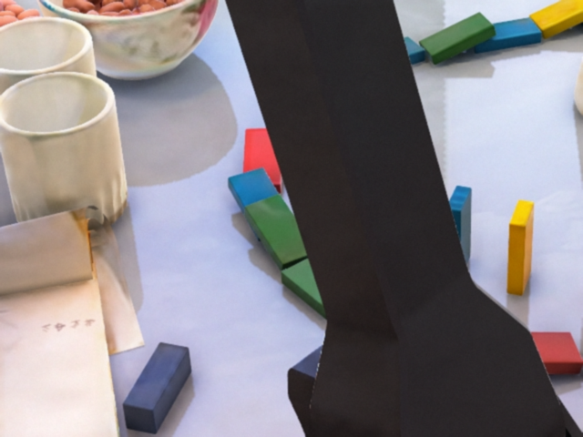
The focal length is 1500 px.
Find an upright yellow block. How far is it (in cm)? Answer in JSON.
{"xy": [515, 264], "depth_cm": 74.1}
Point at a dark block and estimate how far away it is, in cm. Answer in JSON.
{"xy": [173, 362], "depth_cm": 70.2}
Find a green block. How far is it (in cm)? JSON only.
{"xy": [437, 44], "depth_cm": 93.9}
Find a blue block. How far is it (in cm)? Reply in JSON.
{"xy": [512, 33], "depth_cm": 94.9}
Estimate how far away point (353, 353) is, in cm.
49.4
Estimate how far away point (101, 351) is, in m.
0.73
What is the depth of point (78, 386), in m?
0.71
